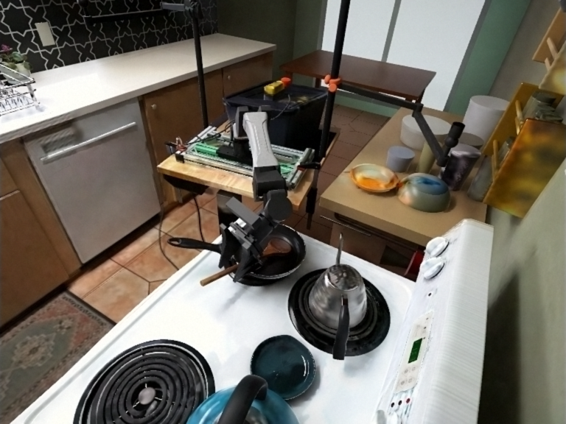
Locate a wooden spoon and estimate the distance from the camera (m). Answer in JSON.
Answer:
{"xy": [278, 246], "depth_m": 0.906}

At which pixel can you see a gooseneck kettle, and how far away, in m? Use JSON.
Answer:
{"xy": [337, 316], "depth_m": 0.705}

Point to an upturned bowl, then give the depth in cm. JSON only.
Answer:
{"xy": [422, 191], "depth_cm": 110.0}

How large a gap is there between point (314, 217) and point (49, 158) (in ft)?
5.49

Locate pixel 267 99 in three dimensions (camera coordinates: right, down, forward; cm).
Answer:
(-6.7, -47.6, 135.9)

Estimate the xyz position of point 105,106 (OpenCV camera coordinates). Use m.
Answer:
(-0.897, -0.535, 1.623)

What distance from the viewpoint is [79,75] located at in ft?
6.11

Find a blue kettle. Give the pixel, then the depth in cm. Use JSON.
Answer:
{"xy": [254, 389], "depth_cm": 44.9}

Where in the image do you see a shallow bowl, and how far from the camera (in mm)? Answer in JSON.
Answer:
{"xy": [363, 177], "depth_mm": 1253}

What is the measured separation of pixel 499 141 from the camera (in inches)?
39.57

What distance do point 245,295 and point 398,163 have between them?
32.76 inches

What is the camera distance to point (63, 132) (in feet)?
4.91

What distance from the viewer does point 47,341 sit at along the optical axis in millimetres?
1584

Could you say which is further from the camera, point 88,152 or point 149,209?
point 149,209

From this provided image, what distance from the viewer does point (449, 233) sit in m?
0.73

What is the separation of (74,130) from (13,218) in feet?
1.58

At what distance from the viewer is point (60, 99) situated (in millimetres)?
1584

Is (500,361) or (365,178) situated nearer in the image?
(500,361)

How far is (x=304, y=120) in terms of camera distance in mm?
1416

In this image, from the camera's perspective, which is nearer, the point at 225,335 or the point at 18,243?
the point at 225,335

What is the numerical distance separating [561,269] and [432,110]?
5.141 ft

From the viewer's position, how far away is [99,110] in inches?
63.44
